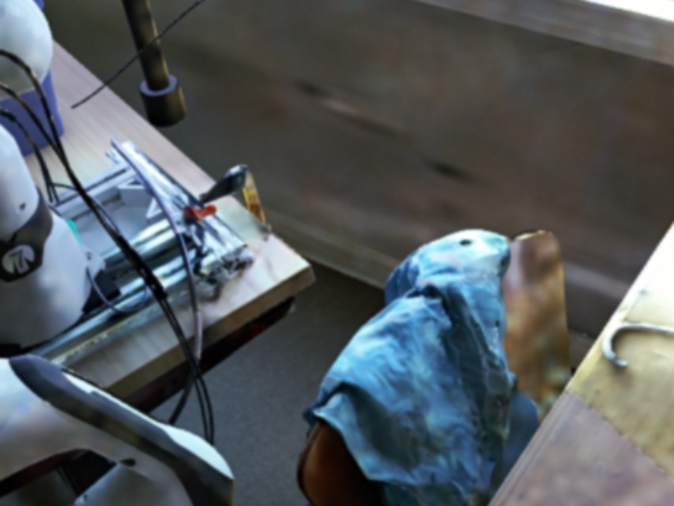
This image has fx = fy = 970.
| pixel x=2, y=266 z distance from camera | 40 inches |
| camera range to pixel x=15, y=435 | 27 inches |
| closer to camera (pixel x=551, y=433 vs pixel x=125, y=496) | pixel x=125, y=496 |
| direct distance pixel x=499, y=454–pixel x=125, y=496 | 16 inches |
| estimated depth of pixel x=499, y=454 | 40 inches |
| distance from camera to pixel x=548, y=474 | 36 inches |
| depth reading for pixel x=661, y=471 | 35 inches |
